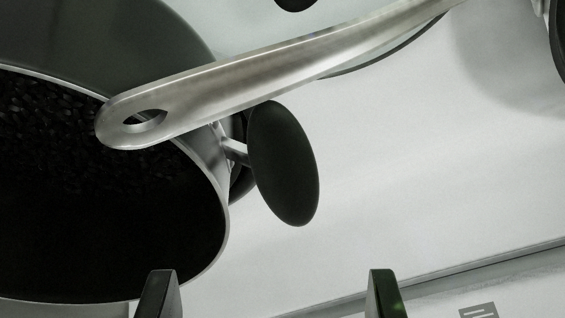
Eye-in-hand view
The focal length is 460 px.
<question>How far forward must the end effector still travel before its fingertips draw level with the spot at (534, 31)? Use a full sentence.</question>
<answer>The gripper's remaining advance to be level with the spot at (534, 31) is 21.5 centimetres.</answer>
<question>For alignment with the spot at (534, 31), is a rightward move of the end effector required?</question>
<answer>yes</answer>
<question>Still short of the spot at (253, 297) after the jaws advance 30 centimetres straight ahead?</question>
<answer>no</answer>
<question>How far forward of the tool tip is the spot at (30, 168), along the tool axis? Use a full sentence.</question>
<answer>The spot at (30, 168) lies ahead of the gripper tips, along the gripper axis, by 20.7 centimetres.</answer>
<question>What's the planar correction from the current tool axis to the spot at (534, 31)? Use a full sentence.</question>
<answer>The sideways and vertical offset from the gripper's axis to the spot at (534, 31) is 17.8 centimetres right and 2.2 centimetres up.</answer>
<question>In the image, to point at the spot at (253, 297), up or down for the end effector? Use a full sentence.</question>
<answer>In the camera picture, the vertical way to aim at the spot at (253, 297) is down.</answer>
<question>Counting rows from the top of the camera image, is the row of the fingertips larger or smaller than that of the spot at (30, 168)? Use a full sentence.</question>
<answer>The row number is larger for the fingertips.</answer>
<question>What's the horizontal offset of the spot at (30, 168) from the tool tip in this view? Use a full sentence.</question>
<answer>Lining my fingers up with the spot at (30, 168) takes a sideways move of 19.7 centimetres left.</answer>
